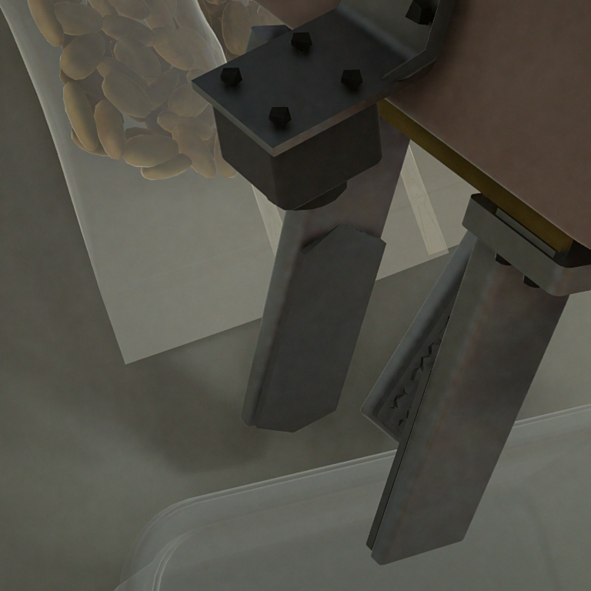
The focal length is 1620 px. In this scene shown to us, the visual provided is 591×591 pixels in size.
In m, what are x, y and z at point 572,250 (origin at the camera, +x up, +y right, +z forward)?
(0.008, 0.051, 0.297)

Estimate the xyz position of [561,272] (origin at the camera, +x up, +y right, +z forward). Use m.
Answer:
(0.004, 0.048, 0.291)

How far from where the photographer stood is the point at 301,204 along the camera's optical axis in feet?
0.982

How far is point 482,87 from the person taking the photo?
29.1 cm

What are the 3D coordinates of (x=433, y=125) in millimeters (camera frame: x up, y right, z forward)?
(32, 26, 303)

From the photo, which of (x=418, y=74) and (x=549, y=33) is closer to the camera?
(x=549, y=33)

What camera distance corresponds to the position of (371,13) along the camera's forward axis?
12.08 inches

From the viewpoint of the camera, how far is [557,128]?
27.8cm

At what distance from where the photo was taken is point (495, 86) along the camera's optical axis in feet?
0.947

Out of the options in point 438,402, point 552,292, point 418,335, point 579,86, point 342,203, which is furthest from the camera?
point 418,335

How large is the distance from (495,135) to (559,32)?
0.079 ft

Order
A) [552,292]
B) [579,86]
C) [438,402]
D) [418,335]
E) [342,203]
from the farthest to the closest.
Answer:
[418,335] → [342,203] → [438,402] → [552,292] → [579,86]

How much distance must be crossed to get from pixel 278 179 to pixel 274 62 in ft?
0.079

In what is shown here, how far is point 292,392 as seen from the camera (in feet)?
1.261

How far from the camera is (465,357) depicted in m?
0.323

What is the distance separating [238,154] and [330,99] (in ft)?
0.072

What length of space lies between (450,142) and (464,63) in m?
0.015

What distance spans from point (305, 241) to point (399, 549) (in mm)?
71

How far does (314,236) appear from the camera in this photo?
1.189 feet

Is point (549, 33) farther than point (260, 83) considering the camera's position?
No

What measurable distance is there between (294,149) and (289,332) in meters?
0.088

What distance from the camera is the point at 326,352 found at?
1.259ft

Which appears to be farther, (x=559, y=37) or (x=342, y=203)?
(x=342, y=203)
